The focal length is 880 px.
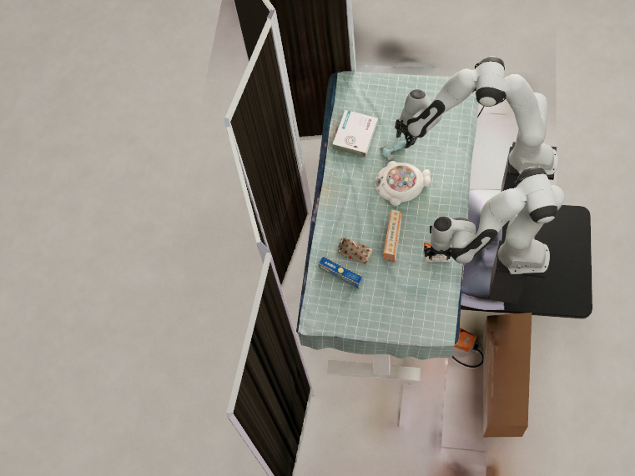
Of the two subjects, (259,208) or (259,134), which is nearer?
(259,134)

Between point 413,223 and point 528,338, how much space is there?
2.790 ft

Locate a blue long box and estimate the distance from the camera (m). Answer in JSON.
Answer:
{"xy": [336, 268], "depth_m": 3.907}

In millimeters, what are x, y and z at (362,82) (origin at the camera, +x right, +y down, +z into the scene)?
(225, -780, 4385)

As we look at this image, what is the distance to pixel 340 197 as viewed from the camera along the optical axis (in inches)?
162.06

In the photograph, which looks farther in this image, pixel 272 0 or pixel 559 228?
pixel 559 228

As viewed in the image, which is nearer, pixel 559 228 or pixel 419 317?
pixel 419 317

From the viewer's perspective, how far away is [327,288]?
12.862 ft

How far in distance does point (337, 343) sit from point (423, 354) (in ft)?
1.25

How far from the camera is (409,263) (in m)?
3.94

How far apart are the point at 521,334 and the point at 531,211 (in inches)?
47.30

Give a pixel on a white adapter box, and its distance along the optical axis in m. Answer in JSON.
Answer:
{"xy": [360, 132], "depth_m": 4.219}

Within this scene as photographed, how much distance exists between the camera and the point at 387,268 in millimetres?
3936

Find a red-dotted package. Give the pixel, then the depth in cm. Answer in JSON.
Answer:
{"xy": [357, 251], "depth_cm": 393.9}

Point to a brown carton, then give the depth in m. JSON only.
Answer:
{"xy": [511, 389], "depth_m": 4.183}

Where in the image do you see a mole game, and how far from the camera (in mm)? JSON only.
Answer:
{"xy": [389, 180], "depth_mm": 4082}

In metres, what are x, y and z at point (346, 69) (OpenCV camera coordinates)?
(0.147, -0.849, 4.419)

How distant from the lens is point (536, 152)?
3.98 meters

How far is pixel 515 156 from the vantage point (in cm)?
404.2

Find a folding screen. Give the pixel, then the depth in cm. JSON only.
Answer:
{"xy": [282, 33], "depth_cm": 415.4}

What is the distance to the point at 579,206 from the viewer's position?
15.125 feet

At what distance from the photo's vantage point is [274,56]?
349.6cm

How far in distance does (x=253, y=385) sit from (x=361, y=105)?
72.17 inches
